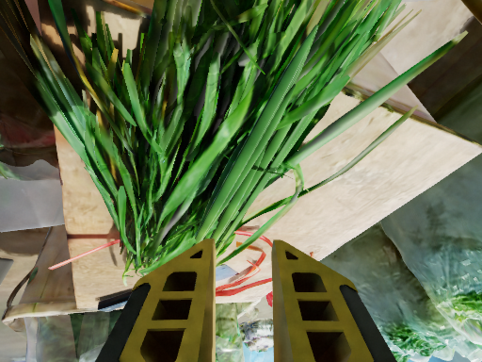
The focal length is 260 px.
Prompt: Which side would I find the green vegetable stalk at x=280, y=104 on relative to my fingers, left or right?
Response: right

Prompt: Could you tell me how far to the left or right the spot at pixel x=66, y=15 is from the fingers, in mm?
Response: 97 left

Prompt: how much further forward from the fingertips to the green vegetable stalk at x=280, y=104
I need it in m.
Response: 0.064

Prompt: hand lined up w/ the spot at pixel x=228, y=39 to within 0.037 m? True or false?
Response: False

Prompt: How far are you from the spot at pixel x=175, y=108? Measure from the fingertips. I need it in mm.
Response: 114

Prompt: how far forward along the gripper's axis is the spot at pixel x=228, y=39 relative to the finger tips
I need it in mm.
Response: 99

